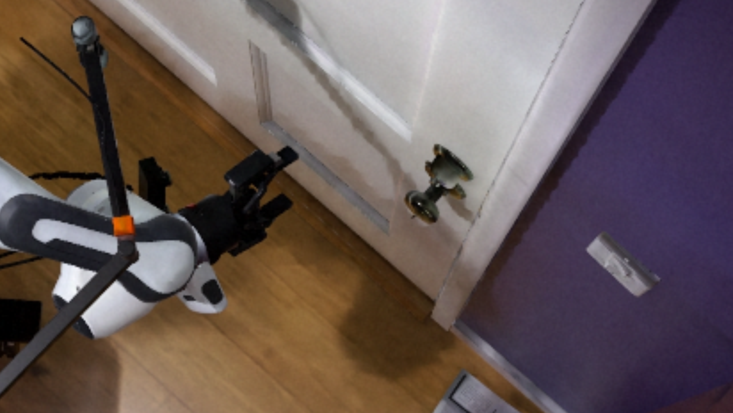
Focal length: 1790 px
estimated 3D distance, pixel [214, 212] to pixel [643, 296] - 1.7ft
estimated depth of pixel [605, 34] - 4.5ft
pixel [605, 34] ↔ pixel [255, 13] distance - 3.3ft
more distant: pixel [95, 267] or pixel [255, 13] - pixel [255, 13]
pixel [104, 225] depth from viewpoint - 6.2ft
